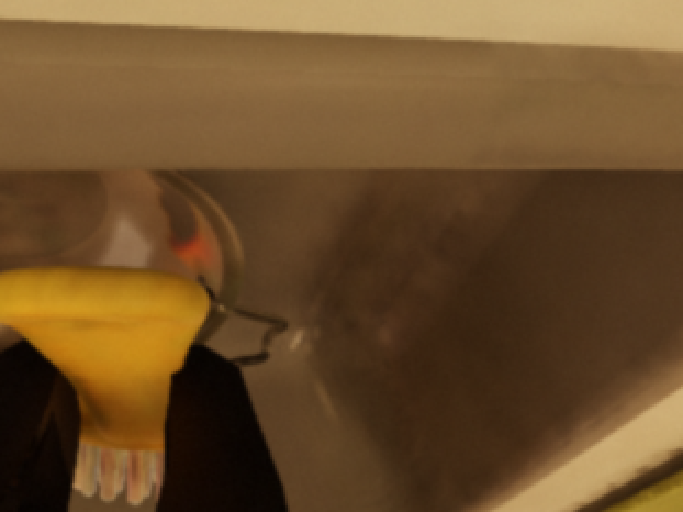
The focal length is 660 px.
farther of the surface at x=565, y=396 and the surface at x=157, y=376: The surface at x=565, y=396
Euclidean distance the surface at x=519, y=159 to the yellow brush at x=141, y=348: 56 mm
range to the yellow brush at x=141, y=348: 93 mm
depth reading for the surface at x=124, y=205: 154 mm
